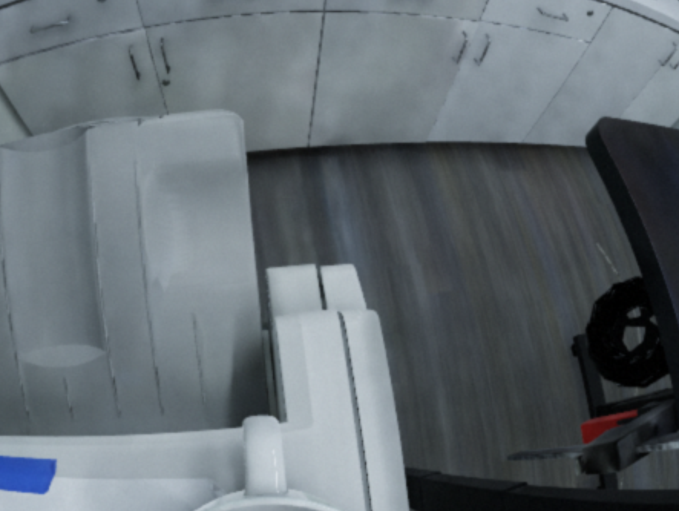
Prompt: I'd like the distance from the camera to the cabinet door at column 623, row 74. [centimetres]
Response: Around 128.5cm

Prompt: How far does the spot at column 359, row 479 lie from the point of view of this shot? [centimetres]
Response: Around 23.3cm

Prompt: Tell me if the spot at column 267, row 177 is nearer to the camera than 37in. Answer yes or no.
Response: No

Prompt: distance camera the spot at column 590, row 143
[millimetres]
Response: Around 240mm

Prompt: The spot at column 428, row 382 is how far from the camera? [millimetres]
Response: Around 1266mm

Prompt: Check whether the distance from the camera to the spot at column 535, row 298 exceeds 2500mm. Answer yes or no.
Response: No

